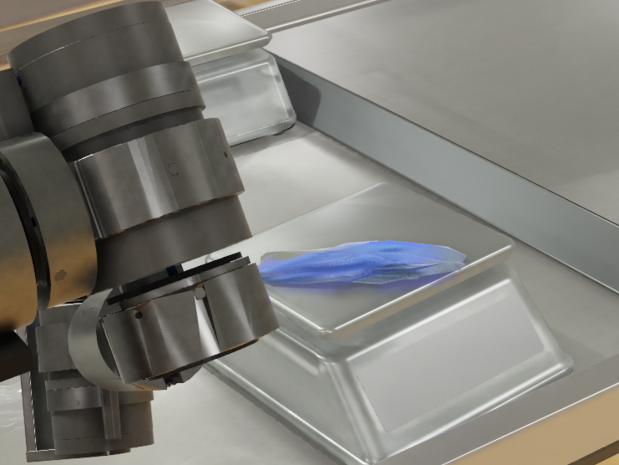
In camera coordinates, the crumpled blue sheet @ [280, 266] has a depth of 1.32 metres.
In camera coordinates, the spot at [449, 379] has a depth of 1.30 metres.
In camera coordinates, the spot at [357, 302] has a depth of 1.28 metres.
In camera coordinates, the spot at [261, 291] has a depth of 0.66 metres.
